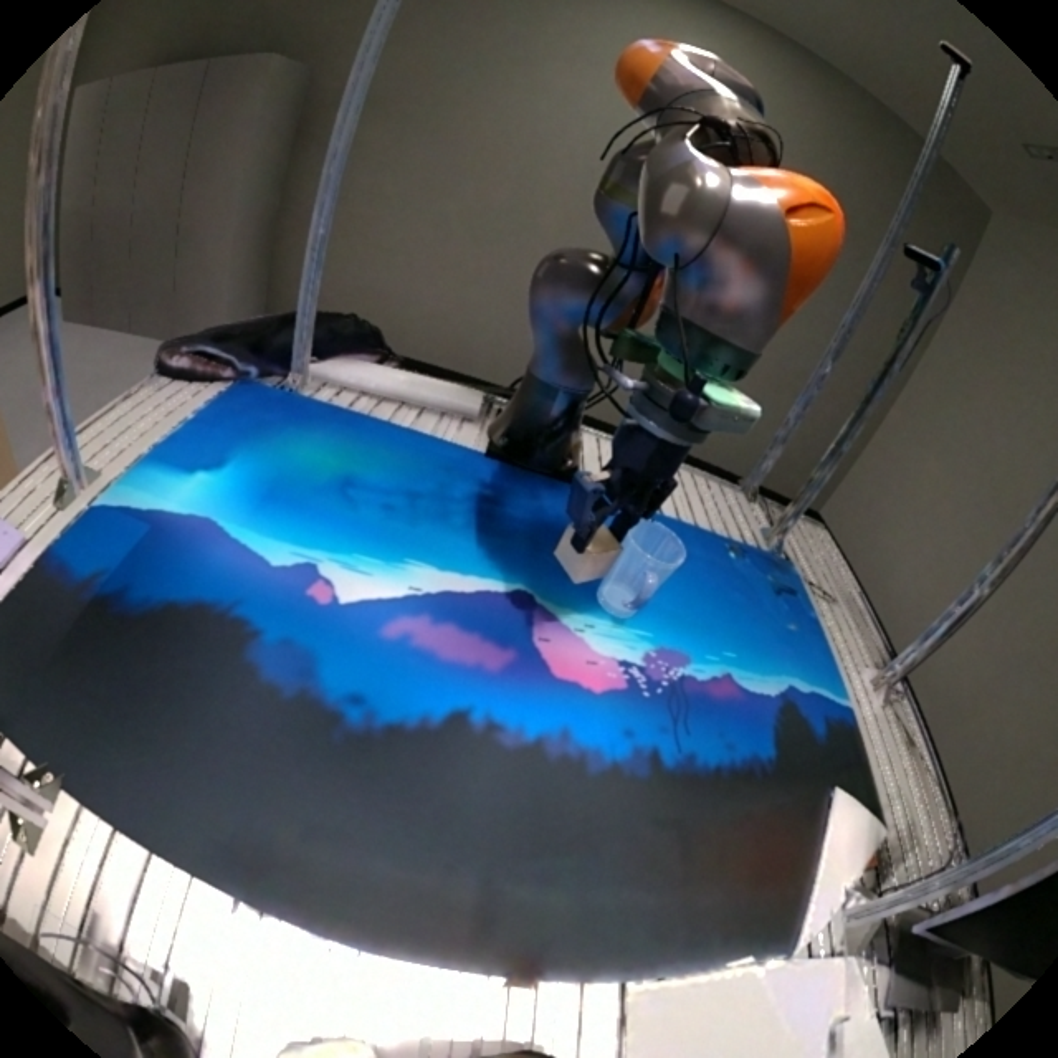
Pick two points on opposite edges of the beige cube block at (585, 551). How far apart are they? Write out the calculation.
Actual size ≈ 6.9 cm
Opposite edges: (564, 567), (611, 533)
Size in pixels = √((611 − 564)² + (567 − 533)²) = 58 px
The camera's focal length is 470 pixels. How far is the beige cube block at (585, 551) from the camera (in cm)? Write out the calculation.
Depth = focal length × actual size ÷ size in pixels = 470 × 6.9 ÷ 58 = 55.9 cm
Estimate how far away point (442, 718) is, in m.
0.469
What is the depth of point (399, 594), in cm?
57.5
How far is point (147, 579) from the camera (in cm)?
44.1
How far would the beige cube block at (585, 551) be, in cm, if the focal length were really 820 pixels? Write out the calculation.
Depth = focal length × actual size ÷ size in pixels = 820 × 6.9 ÷ 58 = 97.6 cm
